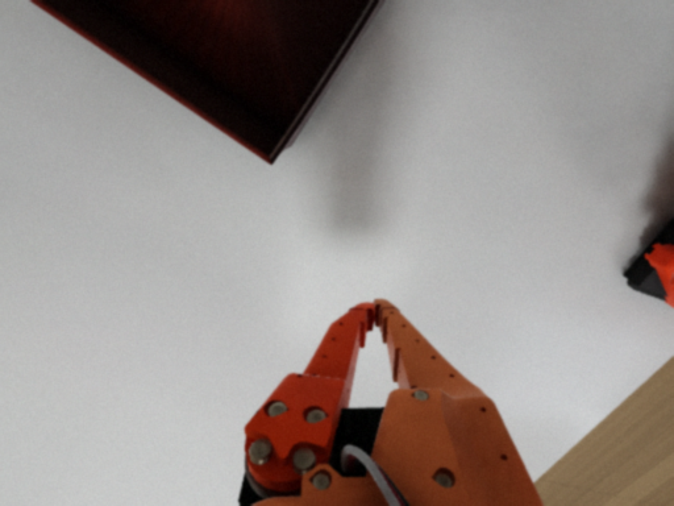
**Compute the norm of the vector from the surface at (129,191) to the surface at (148,478). In centimetres, please. No need to be exact.**
29

**Assess if the surface at (148,478) is at a larger distance from the camera than the surface at (170,148). Return a boolean.**
True

**Which of the surface at (129,191) or the surface at (40,345) is the shorter distance from the camera?**
surface at (129,191)

**At what distance from the camera does the surface at (525,139) appear in centimetres? No need to be exact.**
19

**How much distance separates the camera from the surface at (360,287) in centimetres? No need to be exact.**
23

**What's the depth to the surface at (356,285) in centimetres? No need to be exact.**
23

**How far from the surface at (170,148) is the surface at (40,345) in centimetres? No need to be exact.**
19

